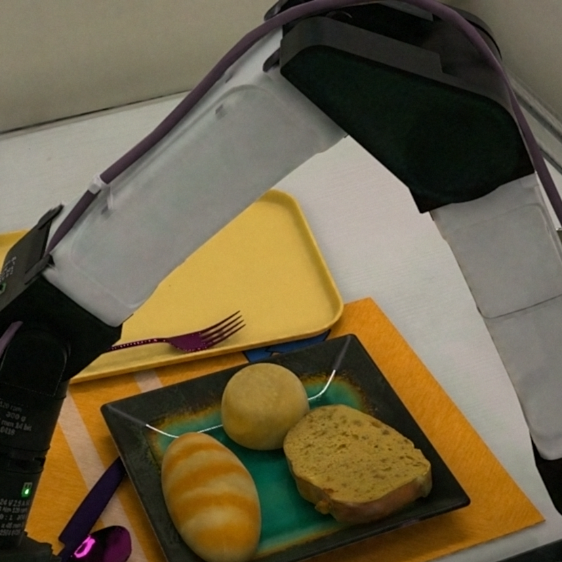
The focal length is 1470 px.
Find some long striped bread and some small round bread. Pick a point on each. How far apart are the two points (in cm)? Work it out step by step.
Long striped bread: pixel (213, 516), depth ≈ 97.6 cm
Small round bread: pixel (257, 422), depth ≈ 105.4 cm
Offset across the image ≈ 6.3 cm
Depth offset = 105.4 - 97.6 = 7.8 cm
Distance = √(offset across the image² + depth offset²) = √(6.3² + 7.8²) = 10.0 cm
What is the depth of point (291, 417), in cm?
106.0
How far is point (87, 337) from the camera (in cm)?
79.2
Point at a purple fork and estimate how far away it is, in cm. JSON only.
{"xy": [177, 342], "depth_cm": 117.6}
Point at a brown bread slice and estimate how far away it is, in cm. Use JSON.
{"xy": [363, 466], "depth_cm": 101.7}
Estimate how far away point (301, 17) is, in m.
0.720
